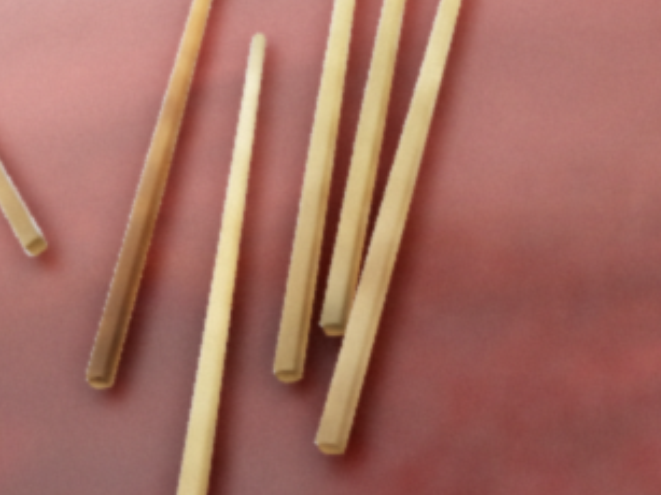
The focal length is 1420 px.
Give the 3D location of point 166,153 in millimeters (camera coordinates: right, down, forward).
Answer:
(-50, -28, 431)

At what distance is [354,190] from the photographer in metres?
0.389

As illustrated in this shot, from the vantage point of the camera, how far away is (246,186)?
413mm

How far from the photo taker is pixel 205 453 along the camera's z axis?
35.6cm

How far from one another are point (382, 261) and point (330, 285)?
0.049 feet

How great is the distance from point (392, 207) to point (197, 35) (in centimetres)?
11.6

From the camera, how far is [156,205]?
421mm

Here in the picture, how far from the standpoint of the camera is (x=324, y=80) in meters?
0.421

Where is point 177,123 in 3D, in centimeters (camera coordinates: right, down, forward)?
(-4.7, -3.8, 44.0)

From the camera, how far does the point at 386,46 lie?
1.379ft

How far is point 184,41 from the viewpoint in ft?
1.506

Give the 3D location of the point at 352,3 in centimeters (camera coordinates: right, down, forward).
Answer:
(0.7, -7.6, 44.2)

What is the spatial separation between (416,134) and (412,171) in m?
0.012

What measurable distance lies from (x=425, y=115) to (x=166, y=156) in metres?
0.084

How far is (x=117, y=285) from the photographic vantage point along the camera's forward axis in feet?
1.319

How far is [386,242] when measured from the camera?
374 mm
